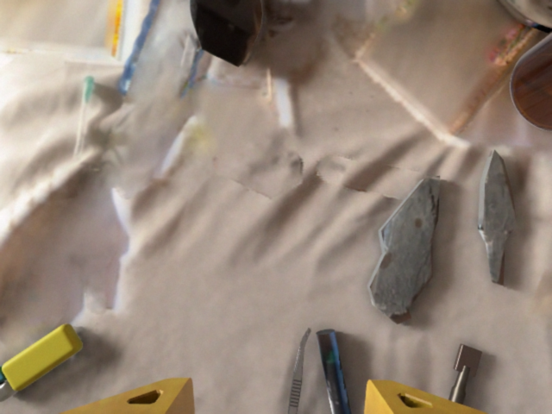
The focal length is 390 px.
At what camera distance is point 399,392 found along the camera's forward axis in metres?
0.080

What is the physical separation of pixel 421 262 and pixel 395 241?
23mm

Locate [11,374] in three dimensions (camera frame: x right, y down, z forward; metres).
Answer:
(-0.172, 0.109, 0.252)

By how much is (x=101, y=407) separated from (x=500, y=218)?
0.911 feet

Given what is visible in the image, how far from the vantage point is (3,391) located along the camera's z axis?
25.1 centimetres

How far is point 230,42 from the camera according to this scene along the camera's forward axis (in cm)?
26.6

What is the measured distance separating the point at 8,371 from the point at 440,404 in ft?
0.921

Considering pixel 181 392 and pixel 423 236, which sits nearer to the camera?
pixel 181 392

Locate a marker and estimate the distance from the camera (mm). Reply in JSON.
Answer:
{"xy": [329, 361], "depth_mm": 254}

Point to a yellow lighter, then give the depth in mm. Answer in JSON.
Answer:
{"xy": [22, 367], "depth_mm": 253}

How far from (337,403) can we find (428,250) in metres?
0.119

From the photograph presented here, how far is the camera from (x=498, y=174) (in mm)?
275

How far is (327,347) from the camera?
0.255m

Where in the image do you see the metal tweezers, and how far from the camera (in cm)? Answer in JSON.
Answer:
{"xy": [297, 384], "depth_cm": 25.8}

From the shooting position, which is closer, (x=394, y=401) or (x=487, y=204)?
(x=394, y=401)

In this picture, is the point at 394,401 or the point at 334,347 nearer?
the point at 394,401

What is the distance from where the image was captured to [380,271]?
0.266 metres

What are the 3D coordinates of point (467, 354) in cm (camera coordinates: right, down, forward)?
(13.0, 10.0, 26.3)

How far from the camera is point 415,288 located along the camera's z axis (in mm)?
265

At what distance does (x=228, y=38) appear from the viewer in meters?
0.265
